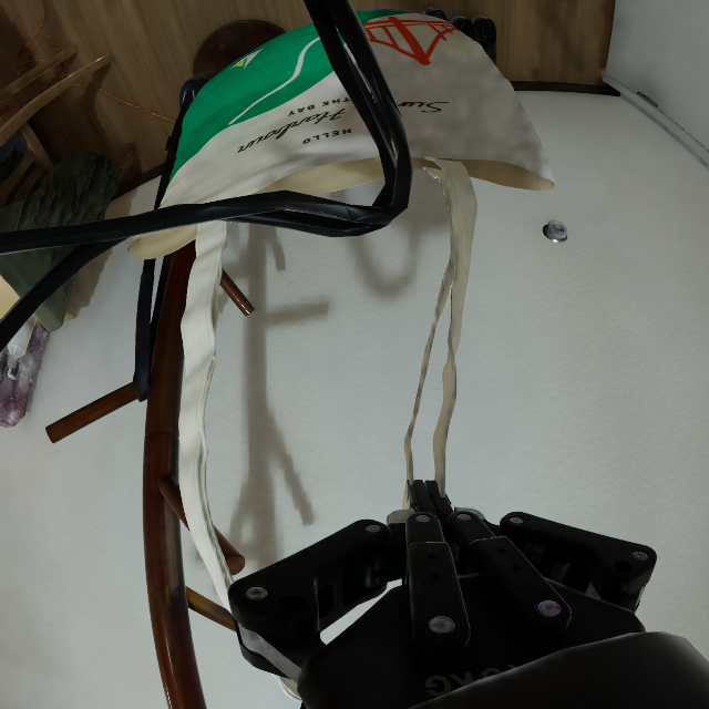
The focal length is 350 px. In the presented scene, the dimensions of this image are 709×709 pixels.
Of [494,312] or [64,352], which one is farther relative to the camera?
[64,352]

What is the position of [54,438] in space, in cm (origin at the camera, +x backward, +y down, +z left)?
(-24.5, 8.0, 28.6)

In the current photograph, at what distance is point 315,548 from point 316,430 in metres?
0.448

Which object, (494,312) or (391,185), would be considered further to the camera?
(494,312)

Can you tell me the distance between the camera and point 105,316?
0.782 meters

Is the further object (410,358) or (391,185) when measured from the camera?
(410,358)

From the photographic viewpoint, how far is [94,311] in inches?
31.73

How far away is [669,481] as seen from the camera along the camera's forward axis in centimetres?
37.3

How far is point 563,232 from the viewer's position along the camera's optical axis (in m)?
0.607

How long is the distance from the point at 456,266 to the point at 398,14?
0.385m

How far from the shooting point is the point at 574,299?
552 millimetres

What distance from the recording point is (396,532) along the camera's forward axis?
0.114m

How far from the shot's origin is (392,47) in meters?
0.269

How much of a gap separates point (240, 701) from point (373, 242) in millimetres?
877

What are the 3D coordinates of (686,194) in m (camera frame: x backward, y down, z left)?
(-0.623, -0.465, -0.963)

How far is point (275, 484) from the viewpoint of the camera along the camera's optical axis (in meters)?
0.506

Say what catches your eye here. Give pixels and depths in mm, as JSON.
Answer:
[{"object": "tote bag", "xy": [456, 84], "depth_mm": 254}]

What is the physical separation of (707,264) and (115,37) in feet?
6.132
